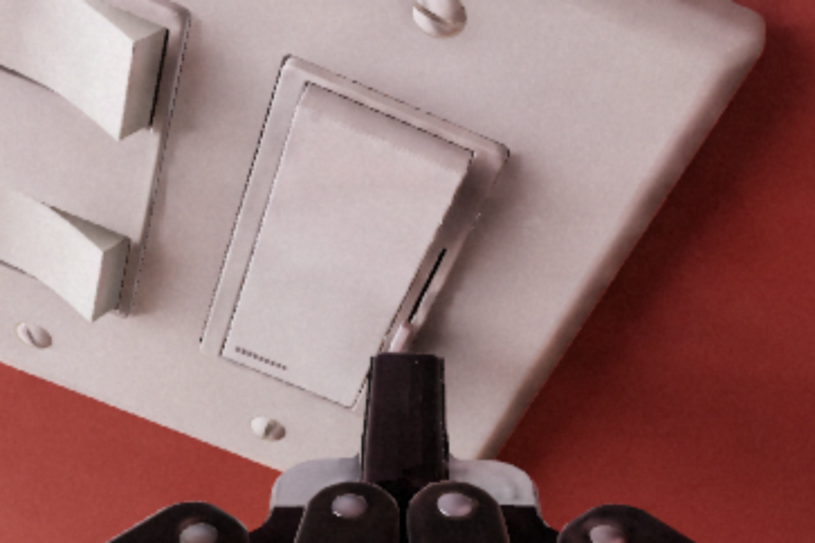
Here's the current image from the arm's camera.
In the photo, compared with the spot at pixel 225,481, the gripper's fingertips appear higher.
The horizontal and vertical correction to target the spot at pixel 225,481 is 39 millimetres left and 44 millimetres down.
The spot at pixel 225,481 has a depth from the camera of 247 millimetres.
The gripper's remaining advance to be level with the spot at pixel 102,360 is 24 millimetres.
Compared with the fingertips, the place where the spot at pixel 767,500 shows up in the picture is lower.
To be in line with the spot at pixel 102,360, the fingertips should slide 56 millimetres left.
